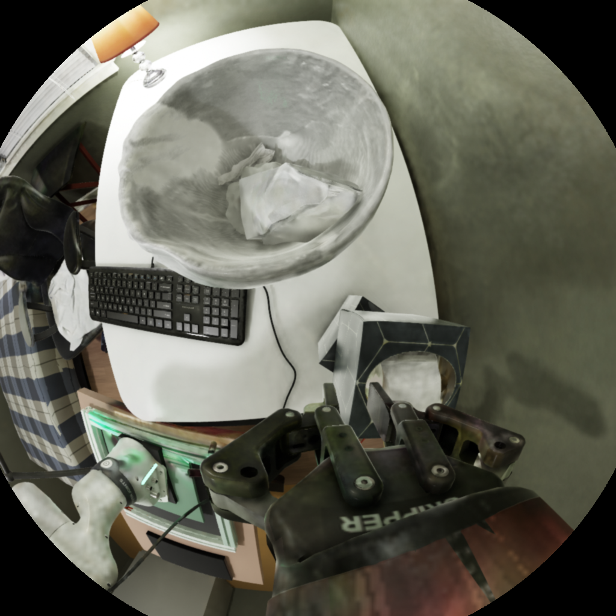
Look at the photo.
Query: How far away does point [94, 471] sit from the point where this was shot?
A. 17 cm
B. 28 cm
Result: B
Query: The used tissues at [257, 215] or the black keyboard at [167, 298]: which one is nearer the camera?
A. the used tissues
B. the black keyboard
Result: A
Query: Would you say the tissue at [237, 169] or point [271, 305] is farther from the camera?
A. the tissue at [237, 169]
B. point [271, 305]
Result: B
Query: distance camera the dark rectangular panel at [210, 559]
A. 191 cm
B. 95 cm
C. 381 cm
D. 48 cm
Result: D
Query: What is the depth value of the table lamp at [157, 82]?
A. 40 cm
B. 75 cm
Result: A
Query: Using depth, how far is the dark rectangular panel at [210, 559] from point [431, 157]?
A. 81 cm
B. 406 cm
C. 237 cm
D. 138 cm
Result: D
